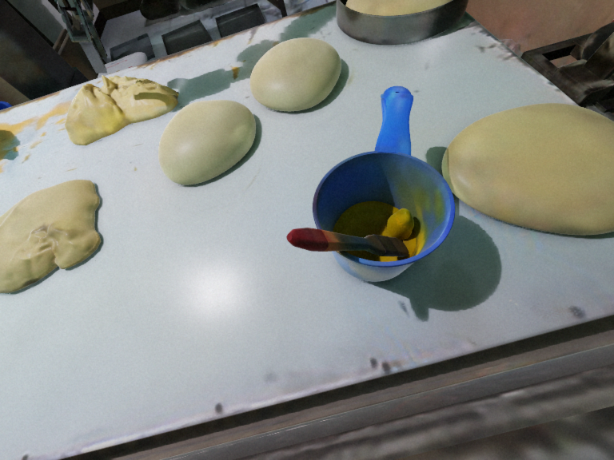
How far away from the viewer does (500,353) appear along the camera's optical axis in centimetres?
35.6

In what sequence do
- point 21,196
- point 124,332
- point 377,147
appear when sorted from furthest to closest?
1. point 21,196
2. point 124,332
3. point 377,147

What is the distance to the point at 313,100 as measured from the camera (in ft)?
1.63

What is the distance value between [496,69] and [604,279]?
0.43m

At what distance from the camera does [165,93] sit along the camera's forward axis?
597mm

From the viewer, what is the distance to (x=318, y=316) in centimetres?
33.5

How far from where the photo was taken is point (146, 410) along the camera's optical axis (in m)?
0.32

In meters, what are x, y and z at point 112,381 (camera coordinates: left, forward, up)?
(0.278, 0.342, -0.217)

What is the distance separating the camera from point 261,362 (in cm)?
32.2

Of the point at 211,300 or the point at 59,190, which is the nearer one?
the point at 211,300

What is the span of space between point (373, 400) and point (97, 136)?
79.3 centimetres

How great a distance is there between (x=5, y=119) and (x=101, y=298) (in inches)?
30.23

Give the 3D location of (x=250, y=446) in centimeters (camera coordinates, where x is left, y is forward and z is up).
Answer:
(5.0, 21.1, -19.1)

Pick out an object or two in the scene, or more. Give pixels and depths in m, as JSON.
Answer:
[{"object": "round metal baking pan", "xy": [380, 27], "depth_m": 0.542}, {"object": "cream dough ball", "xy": [191, 136], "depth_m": 0.445}, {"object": "blue cup", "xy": [388, 174], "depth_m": 0.309}]

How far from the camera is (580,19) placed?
106.4 cm

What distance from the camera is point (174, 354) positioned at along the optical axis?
344 mm

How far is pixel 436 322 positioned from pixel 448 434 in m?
0.17

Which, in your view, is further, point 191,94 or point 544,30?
point 544,30
